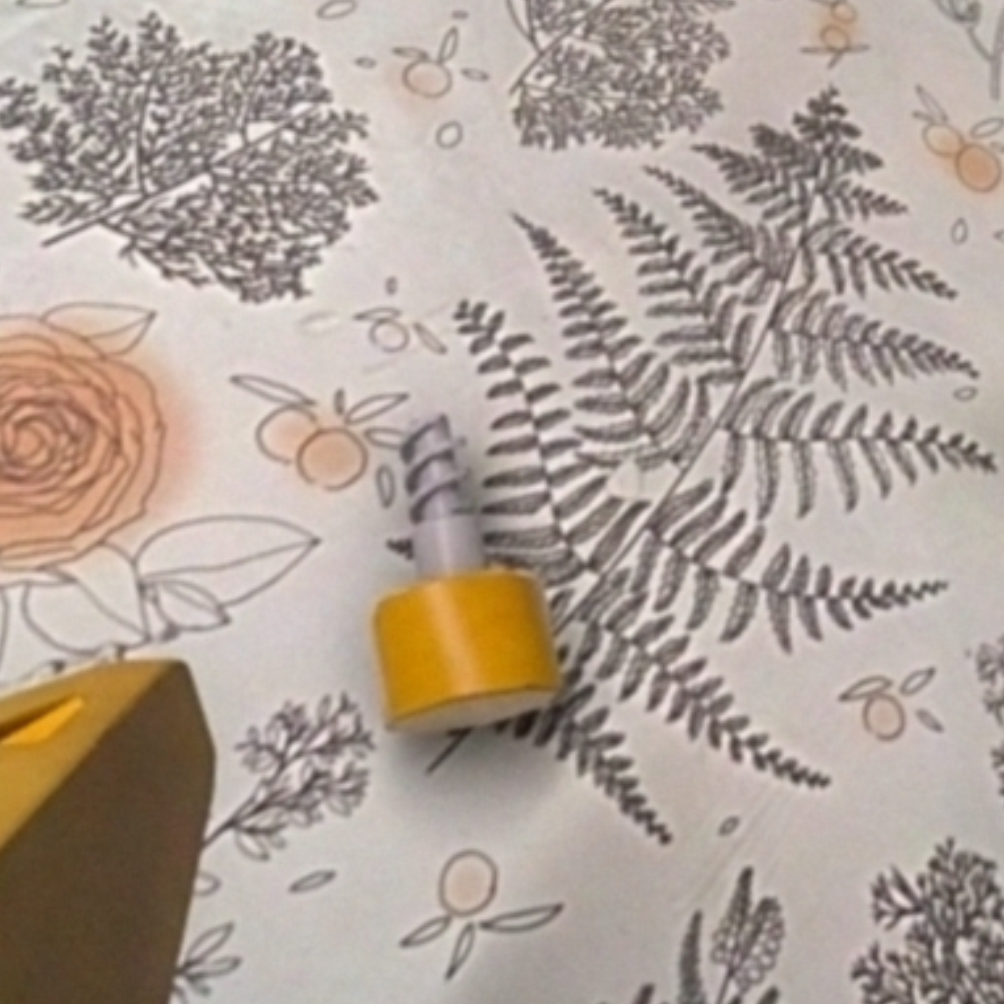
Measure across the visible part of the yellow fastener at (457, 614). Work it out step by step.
True size ≈ 4.6 cm
Endpoints: (425, 415), (476, 725)
Size in pixels = √((476 − 425)² + (725 − 415)²) = 314 px
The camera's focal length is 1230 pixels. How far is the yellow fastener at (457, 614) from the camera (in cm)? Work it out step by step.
Depth = focal length × true size / size in pixels = 1230 × 4.6 / 314 = 18.0 cm
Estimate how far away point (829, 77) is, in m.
0.270
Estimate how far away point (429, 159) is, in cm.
22.9
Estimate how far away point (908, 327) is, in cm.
24.5
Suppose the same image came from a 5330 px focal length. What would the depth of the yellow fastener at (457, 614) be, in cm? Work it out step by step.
Depth = focal length × true size / size in pixels = 5330 × 4.6 / 314 = 78.1 cm
